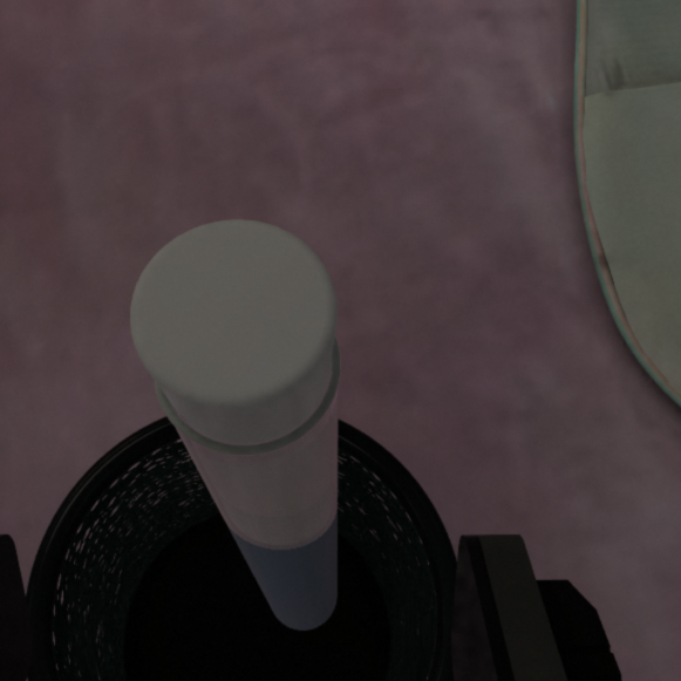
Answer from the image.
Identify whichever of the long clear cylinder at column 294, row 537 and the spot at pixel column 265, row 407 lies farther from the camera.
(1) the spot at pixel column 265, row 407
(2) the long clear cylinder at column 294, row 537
(2)
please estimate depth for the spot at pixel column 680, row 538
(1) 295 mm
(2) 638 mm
(1)
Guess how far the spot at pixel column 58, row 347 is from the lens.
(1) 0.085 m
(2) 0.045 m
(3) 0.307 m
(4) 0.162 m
(3)
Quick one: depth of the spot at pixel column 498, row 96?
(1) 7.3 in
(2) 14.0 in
(2)
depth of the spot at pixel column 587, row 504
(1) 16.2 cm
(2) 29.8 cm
(2)
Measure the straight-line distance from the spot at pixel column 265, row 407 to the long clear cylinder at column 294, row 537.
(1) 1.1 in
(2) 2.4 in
(2)
